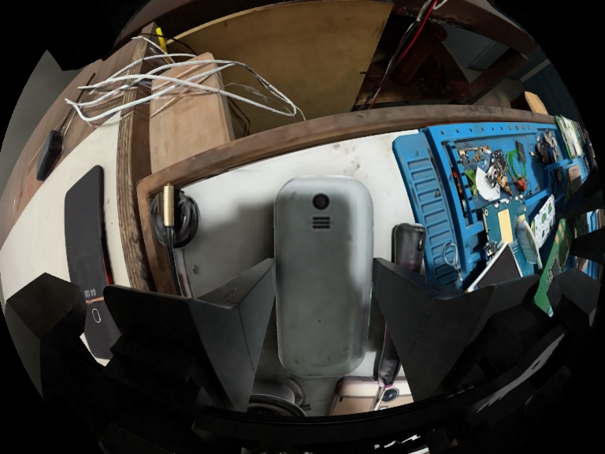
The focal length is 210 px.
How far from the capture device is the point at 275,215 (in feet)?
0.35

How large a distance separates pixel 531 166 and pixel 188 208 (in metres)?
0.29

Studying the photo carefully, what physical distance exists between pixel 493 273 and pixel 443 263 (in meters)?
0.04

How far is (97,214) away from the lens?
11.1 centimetres

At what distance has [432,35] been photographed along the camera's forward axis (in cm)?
25.2

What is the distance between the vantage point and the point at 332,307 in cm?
10.3

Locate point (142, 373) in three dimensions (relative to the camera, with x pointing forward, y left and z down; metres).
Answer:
(0.032, 0.038, 0.035)

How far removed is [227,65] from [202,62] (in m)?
0.03

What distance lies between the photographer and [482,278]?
0.10m

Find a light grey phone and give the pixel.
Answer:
(307, 330)

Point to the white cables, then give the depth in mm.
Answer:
[128, 105], 109 mm

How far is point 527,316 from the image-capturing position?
0.100 ft

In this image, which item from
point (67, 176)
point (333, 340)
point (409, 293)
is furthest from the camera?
point (67, 176)

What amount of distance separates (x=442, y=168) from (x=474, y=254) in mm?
61

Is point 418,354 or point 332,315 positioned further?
point 332,315

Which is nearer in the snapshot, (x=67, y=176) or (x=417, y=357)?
(x=417, y=357)

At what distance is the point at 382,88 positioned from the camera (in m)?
0.48

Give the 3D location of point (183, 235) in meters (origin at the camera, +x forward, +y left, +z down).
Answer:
(0.114, 0.070, 0.005)

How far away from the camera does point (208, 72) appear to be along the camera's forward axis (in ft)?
0.44
